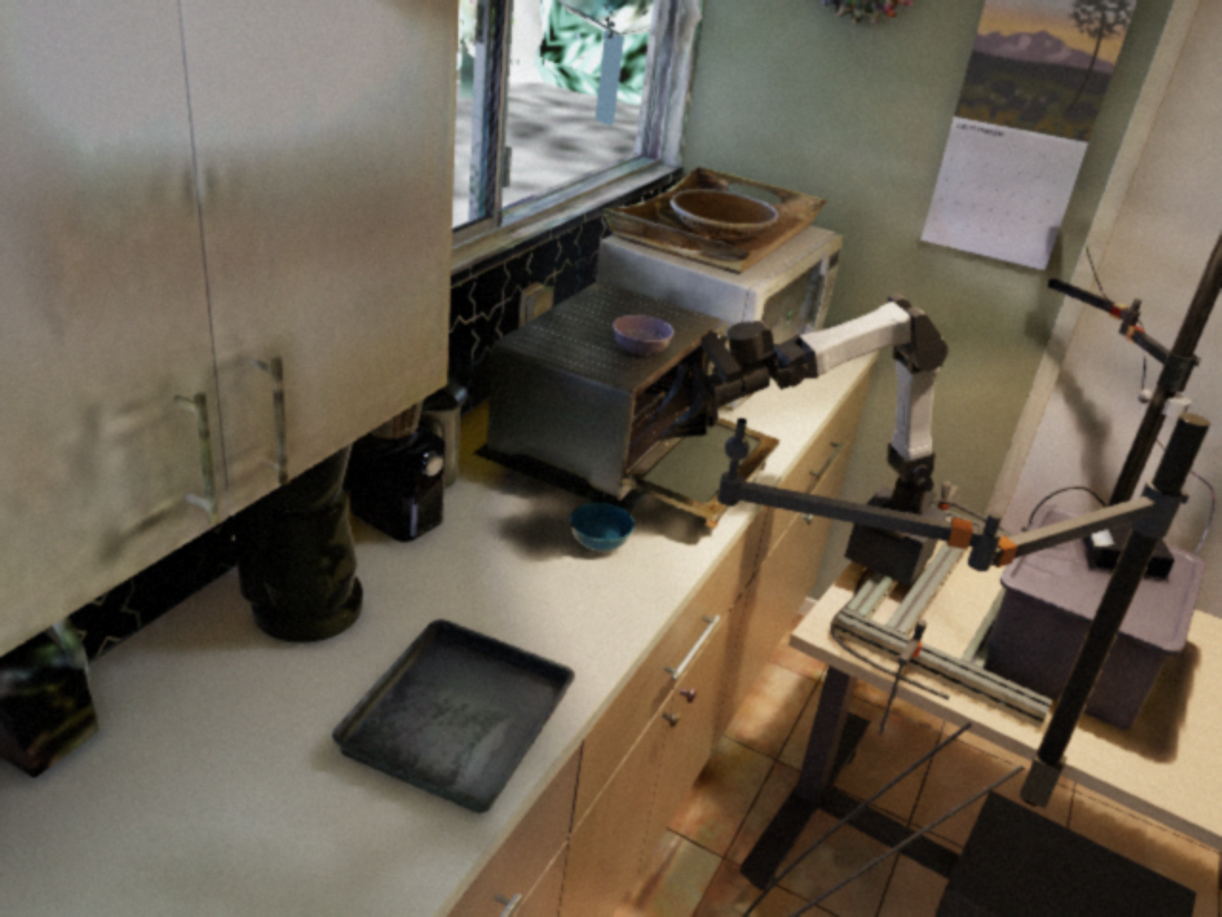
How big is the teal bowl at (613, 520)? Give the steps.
Real size ≈ 11.0 cm
Edge pixels: (572, 526), (633, 526)
Size in the image = 633 - 572 = 61 px
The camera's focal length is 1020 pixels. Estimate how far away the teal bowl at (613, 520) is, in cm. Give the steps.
Distance from the camera = focal length · real size / size in the image = 1020 · 11.0 / 61 = 183.9 cm
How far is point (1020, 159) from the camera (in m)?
2.38
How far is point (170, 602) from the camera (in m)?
1.56
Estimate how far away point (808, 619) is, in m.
1.97
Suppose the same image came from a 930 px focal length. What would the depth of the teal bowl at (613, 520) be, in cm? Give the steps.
Distance from the camera = focal length · real size / size in the image = 930 · 11.0 / 61 = 167.7 cm
